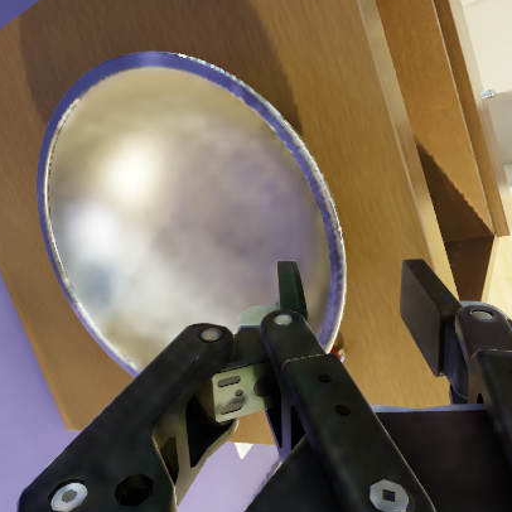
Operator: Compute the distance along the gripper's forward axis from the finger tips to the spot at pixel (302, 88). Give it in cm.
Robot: 13.1 cm
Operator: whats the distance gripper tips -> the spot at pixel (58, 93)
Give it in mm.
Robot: 297 mm
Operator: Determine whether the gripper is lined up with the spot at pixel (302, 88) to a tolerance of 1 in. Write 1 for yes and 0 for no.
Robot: 0
